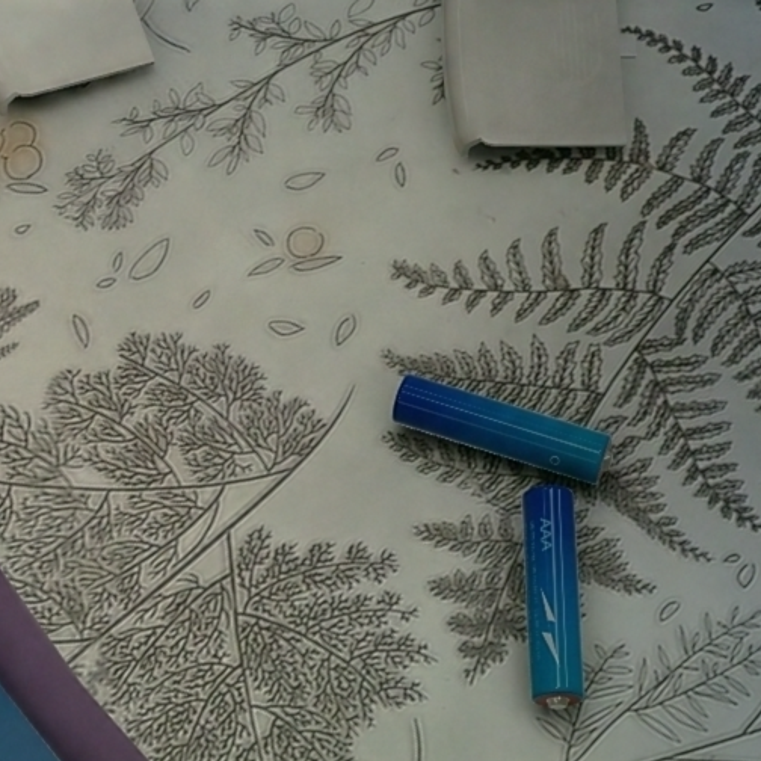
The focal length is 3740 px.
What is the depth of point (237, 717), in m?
0.74
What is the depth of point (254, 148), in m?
0.78
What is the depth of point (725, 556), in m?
0.74
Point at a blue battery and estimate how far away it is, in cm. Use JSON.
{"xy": [560, 692], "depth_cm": 71.9}
